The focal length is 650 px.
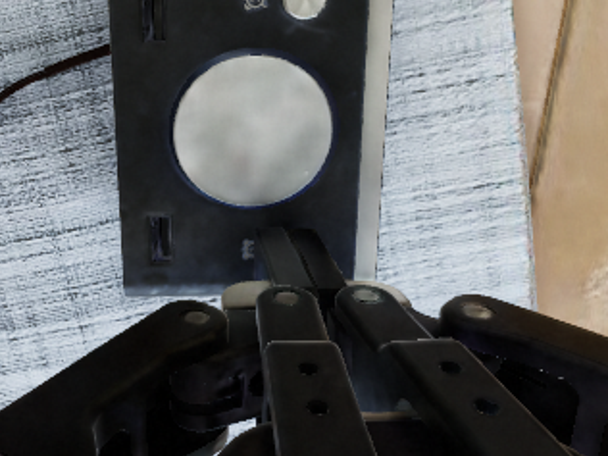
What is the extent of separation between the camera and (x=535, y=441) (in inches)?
3.57

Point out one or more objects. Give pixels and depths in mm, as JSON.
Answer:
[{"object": "black box", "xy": [226, 77], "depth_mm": 155}]

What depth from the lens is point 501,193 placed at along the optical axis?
0.839ft

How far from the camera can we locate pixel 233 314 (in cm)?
13.2

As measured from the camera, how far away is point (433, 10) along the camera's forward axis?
0.227m

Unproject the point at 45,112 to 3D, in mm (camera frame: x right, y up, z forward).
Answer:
(-94, 41, 214)

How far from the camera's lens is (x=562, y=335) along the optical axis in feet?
0.406

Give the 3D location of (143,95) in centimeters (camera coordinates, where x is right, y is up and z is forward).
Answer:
(-4.2, 3.4, 15.6)

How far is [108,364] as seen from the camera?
102mm

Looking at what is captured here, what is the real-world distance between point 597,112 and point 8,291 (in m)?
0.223

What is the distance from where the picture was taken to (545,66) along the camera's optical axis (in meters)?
0.246

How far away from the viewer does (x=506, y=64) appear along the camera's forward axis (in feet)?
0.782
